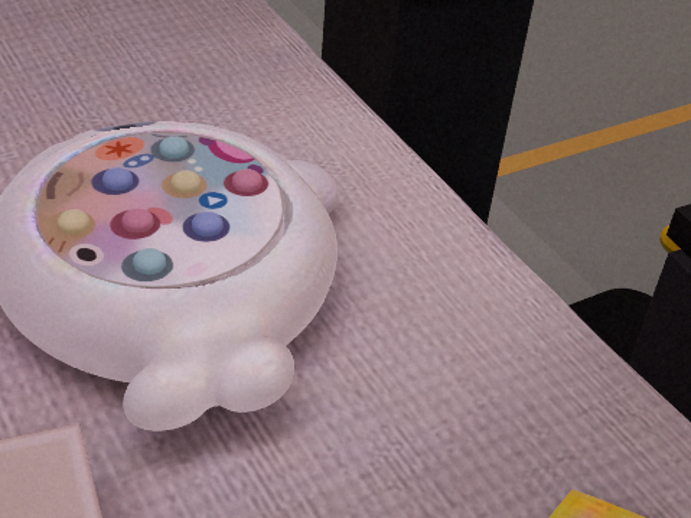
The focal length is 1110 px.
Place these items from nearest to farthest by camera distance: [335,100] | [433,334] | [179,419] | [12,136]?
[179,419] < [433,334] < [12,136] < [335,100]

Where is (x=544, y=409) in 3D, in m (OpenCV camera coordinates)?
(0.108, 0.081, 0.604)

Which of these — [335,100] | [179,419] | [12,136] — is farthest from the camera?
[335,100]

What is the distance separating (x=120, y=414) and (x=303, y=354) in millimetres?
109

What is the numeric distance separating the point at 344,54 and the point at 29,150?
41.9cm

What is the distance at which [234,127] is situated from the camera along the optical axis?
0.783 m

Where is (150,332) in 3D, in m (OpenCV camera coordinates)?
(-0.101, 0.038, 0.565)

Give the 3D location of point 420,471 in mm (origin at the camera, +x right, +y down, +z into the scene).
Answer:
(38, 109, 565)

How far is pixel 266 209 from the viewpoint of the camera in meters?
0.635

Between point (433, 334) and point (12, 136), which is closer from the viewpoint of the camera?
point (433, 334)

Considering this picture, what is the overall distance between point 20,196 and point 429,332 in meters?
0.249

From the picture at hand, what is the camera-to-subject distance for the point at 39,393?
585mm

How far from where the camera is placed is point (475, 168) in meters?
1.132

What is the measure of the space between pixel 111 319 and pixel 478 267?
0.237 metres

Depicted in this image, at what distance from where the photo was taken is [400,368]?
0.619 meters

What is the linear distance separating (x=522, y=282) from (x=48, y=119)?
1.150ft

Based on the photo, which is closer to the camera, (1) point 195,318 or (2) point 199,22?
(1) point 195,318

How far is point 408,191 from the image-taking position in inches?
29.20

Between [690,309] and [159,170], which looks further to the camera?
[690,309]

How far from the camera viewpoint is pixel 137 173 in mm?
652

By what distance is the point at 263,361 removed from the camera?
556 millimetres

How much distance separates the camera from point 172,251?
0.602 metres

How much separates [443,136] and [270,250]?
0.499 metres
